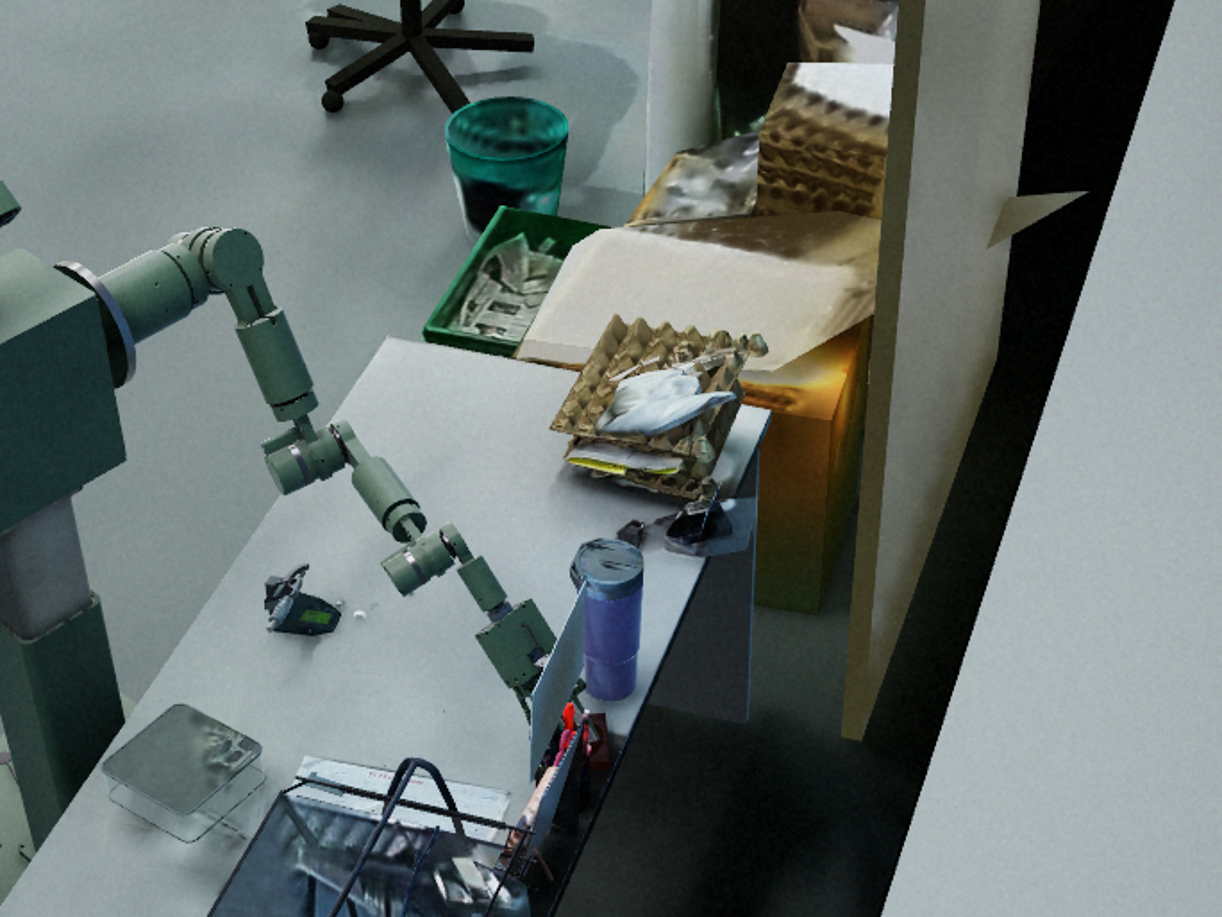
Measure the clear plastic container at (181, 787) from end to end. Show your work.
Actual span ≈ 18.6 cm
Opposite edges: (134, 814), (232, 729)
Apparent span = √((232 - 134)² + (814 - 729)²) = 130 px
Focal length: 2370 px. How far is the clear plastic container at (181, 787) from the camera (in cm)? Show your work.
Distance = focal length · actual span / apparent span = 2370 · 18.6 / 130 = 339.1 cm
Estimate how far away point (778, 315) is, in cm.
455.2
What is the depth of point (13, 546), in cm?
337.0
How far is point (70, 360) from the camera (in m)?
3.25
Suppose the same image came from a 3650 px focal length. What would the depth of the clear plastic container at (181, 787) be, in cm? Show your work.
Distance = focal length · actual span / apparent span = 3650 · 18.6 / 130 = 522.2 cm
